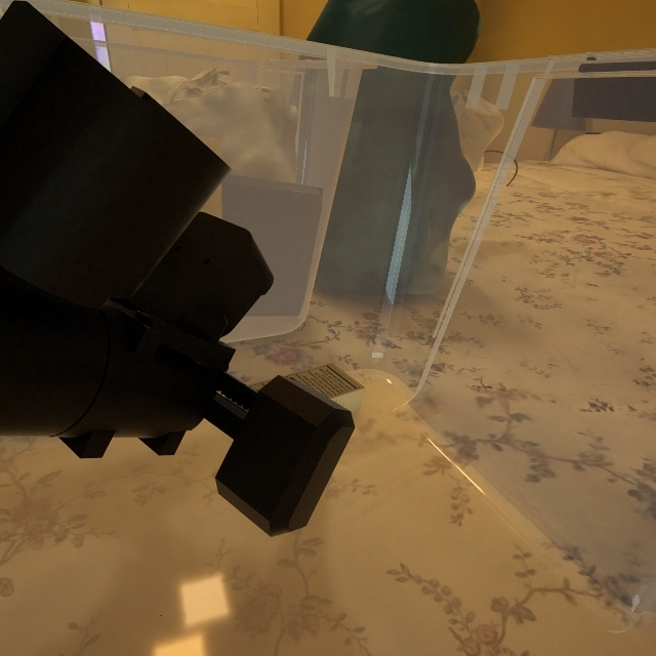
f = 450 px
Along the viewing direction, how far away is the spot at pixel x=60, y=73?
A) 11.4 centimetres
B) 6.1 centimetres
-> A)
Along the viewing direction, how far away is the spot at pixel x=97, y=148?
A) 11.6 centimetres
B) 22.5 centimetres
C) 3.1 centimetres
D) 5.9 centimetres
-> A)
Along the viewing direction, how far away is the spot at pixel x=203, y=199?
A) 27.5 centimetres
B) 52.8 centimetres
C) 7.5 centimetres
D) 14.4 centimetres
-> D)
Along the viewing direction, how far away is the spot at pixel x=70, y=118?
A) 26.4 centimetres
B) 11.4 centimetres
C) 40.3 centimetres
D) 17.3 centimetres
-> B)
Along the viewing direction, how far away is the spot at pixel x=237, y=316?
A) 33.8 centimetres
B) 21.6 centimetres
-> B)
Along the viewing direction, how far away is the spot at pixel x=333, y=452?
A) 19.6 centimetres
B) 9.9 centimetres
-> A)
